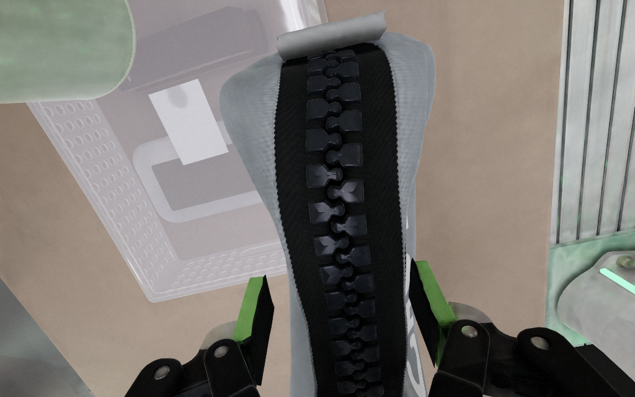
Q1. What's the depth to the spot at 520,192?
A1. 30.9 cm

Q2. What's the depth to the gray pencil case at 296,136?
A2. 8.1 cm

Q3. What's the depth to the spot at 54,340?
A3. 39.2 cm

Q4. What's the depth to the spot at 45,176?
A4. 30.4 cm

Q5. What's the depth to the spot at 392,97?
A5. 8.1 cm

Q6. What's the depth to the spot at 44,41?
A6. 13.2 cm

